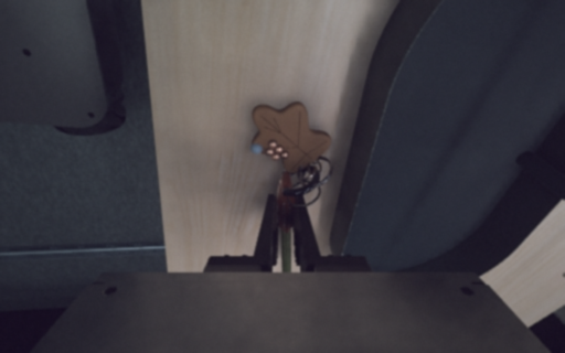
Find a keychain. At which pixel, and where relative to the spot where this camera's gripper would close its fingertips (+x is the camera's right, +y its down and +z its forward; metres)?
(307, 146), offset (0.013, -0.043, -0.027)

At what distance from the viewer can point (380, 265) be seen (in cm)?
30.2

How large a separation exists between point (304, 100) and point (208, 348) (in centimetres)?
12.9

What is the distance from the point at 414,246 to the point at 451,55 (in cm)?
18.7

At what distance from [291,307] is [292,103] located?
107 mm

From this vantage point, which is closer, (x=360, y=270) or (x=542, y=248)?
(x=360, y=270)

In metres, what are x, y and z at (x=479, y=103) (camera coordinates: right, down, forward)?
(0.125, -0.046, 0.187)

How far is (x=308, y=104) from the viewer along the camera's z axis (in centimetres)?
17.0

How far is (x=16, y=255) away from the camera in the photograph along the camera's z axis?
123.4cm

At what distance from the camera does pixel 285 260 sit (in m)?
0.22

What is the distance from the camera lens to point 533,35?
6.41 inches

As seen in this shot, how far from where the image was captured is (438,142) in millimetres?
204

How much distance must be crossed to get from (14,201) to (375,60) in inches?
55.91

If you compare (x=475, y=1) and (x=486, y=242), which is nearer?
(x=475, y=1)

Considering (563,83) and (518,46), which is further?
(563,83)

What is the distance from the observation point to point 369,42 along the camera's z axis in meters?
0.15

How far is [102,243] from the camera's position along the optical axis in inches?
51.90

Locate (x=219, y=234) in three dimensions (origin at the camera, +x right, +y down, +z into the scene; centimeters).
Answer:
(-5.0, 4.6, 23.3)
